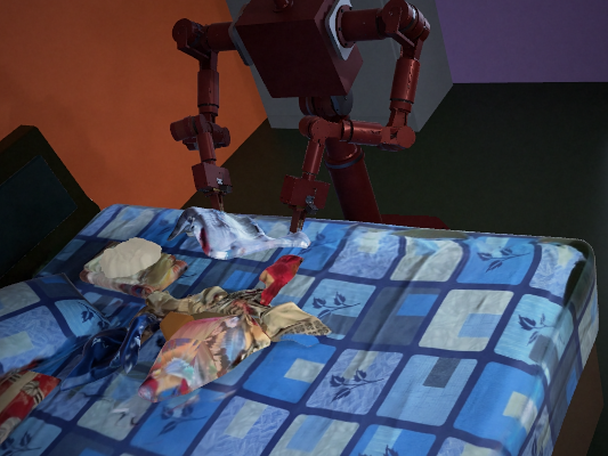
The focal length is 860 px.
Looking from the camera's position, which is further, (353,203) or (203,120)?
(353,203)

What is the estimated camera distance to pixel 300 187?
2.347 metres

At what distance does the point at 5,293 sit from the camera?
2.775 meters

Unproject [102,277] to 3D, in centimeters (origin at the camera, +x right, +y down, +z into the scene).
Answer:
(-67.0, 16.5, 288.0)

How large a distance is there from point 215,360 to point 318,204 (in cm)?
51.6

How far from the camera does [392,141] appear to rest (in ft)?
8.170

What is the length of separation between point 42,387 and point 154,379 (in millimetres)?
404

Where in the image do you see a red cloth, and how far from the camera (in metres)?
(276, 279), 2.564 metres

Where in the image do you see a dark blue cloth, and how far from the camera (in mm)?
[99, 360], 2550 mm

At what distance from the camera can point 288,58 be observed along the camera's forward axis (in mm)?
2712

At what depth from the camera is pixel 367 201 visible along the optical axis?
308.8cm

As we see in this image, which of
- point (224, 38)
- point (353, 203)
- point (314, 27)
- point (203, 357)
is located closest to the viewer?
point (203, 357)

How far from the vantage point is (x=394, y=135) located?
250.6 centimetres

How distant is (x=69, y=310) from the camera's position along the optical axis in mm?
2740

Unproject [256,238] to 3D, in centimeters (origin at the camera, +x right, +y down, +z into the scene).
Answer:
(-13.1, 3.0, 236.6)

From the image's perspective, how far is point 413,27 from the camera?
249.5cm

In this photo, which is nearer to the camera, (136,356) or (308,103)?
(136,356)

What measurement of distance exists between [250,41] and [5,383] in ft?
4.160

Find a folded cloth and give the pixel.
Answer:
(134,290)

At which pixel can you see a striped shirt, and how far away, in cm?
(241, 234), 235.6 cm

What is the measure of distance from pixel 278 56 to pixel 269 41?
0.060m
